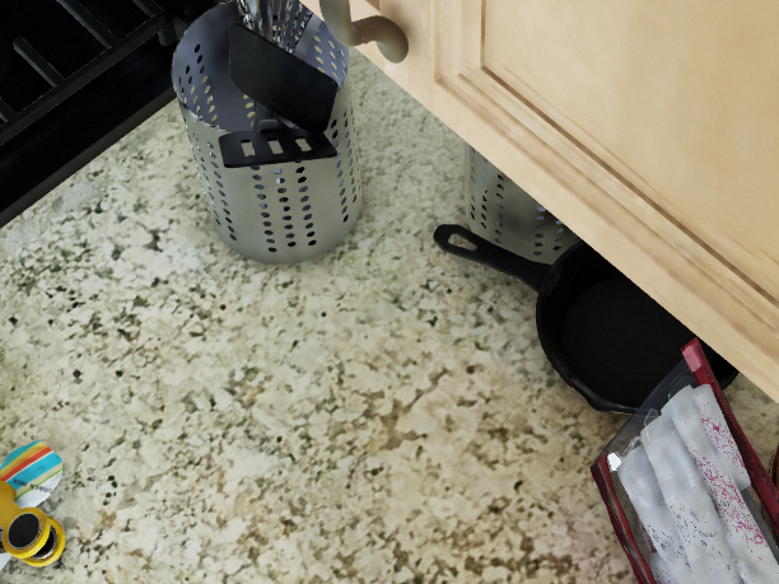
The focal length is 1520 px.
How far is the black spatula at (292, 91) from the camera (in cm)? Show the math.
Real size ≈ 7.2 cm
Edge pixels: (229, 53), (331, 114)
Size in pixels = √((331 − 229)² + (114 − 53)²) = 119 px
Distance = focal length × real size ÷ size in pixels = 1520 × 7.2 ÷ 119 = 92.0 cm
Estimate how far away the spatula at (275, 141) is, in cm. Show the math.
Real size ≈ 6.6 cm
Edge pixels: (219, 147), (325, 136)
Size in pixels = √((325 − 219)² + (147 − 136)²) = 107 px
Distance = focal length × real size ÷ size in pixels = 1520 × 6.6 ÷ 107 = 93.8 cm
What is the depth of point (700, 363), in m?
0.96
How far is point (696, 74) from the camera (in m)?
0.45
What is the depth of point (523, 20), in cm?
50.8
